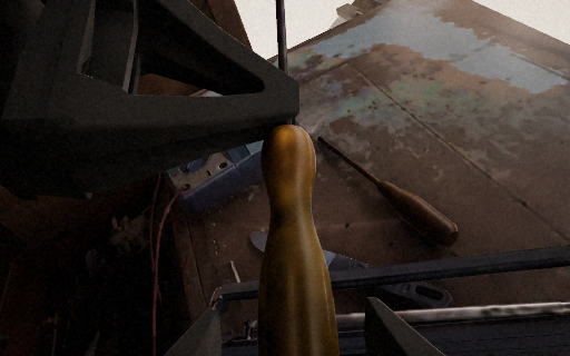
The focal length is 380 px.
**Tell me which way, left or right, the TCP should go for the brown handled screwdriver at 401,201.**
right

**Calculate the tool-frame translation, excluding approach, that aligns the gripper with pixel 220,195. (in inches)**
left: 2.5 and down: 3.5

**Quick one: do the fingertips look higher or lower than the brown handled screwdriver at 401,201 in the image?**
lower

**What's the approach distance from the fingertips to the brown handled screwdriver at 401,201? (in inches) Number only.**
7.5

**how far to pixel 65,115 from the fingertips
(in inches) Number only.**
3.3

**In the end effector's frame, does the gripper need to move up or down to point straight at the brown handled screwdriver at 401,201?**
down

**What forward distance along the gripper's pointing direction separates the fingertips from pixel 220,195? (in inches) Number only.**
10.4

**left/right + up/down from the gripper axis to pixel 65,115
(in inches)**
left: 2.2 and up: 2.3

